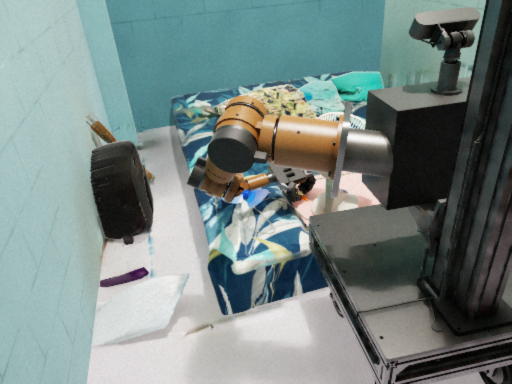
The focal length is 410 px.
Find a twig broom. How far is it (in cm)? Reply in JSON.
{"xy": [99, 129], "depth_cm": 222.1}
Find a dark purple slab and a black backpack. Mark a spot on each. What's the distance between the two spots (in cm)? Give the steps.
Dark purple slab: at (117, 279), depth ≈ 180.1 cm
Black backpack: at (117, 170), depth ≈ 190.5 cm
Offset in the image plane ≈ 48.5 cm
Depth offset = 190.5 - 180.1 = 10.4 cm
Straight-line distance = √(offset in the image plane² + depth offset²) = √(48.5² + 10.4²) = 49.6 cm
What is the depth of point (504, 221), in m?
0.851
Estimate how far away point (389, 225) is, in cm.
136.4
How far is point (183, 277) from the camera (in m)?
1.575
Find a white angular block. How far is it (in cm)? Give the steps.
Pixel: (139, 312)
Edge pixels: (133, 286), (147, 332)
Size in pixels = √((147 - 133)² + (332 - 286)²) = 48 px
Physical size ≈ 18.1 cm
Depth = focal length · physical size / size in pixels = 410 · 18.1 / 48 = 154.6 cm
